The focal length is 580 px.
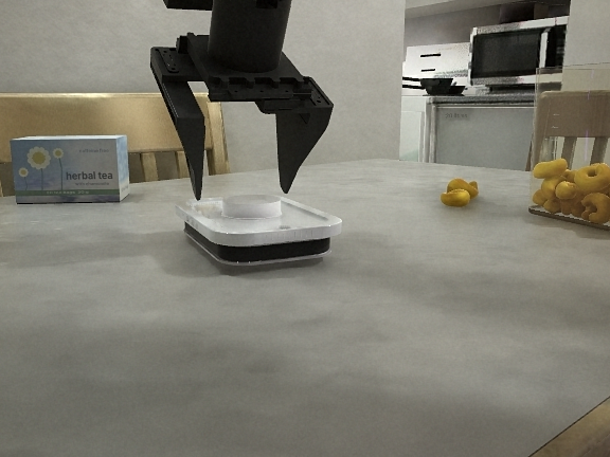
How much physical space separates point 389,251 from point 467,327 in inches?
6.53

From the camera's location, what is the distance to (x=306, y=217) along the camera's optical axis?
0.47 metres

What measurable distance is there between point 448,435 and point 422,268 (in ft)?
0.74

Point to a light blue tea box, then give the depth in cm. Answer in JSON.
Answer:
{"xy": [65, 161], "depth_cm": 69.5}

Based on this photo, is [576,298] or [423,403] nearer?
[423,403]

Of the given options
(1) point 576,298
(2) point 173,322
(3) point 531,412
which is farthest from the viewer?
(1) point 576,298

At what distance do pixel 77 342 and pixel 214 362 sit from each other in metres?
0.08

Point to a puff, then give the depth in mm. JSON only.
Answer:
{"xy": [455, 197], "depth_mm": 680}

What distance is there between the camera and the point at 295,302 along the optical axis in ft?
1.19

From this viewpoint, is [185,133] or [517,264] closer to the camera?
[185,133]

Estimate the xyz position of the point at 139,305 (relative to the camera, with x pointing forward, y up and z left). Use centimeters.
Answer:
(35.3, -4.7, 10.2)

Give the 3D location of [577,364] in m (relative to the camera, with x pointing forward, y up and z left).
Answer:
(0.283, -0.064, -0.127)

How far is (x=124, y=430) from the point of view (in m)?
0.22

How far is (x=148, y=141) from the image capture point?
37.77 inches

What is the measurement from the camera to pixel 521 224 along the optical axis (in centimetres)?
59.2

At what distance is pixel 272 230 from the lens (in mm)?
417

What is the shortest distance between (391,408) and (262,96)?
0.26 metres

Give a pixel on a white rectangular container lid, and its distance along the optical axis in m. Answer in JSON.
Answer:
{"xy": [291, 227], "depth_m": 0.424}

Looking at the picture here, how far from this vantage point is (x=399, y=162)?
1173mm

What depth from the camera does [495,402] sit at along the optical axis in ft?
0.81
